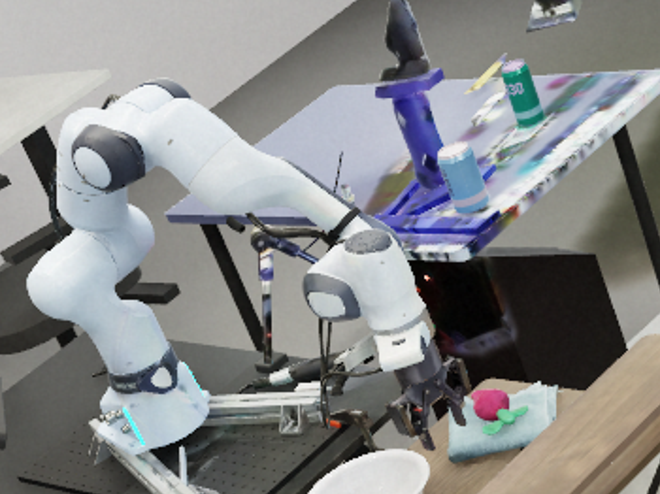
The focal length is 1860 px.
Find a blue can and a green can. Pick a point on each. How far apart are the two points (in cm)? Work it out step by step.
Blue can: pixel (474, 193), depth: about 359.1 cm
Green can: pixel (530, 108), depth: about 386.8 cm
Difference in the image plane: about 25.1 cm
Depth difference = 386.8 - 359.1 = 27.7 cm
Straight-line distance = sqrt(difference in the image plane^2 + depth difference^2) = sqrt(25.1^2 + 27.7^2) = 37.4 cm
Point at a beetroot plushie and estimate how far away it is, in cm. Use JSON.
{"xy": [489, 398], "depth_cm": 301.0}
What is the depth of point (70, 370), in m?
3.753
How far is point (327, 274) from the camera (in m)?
2.729
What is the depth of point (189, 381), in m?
3.227
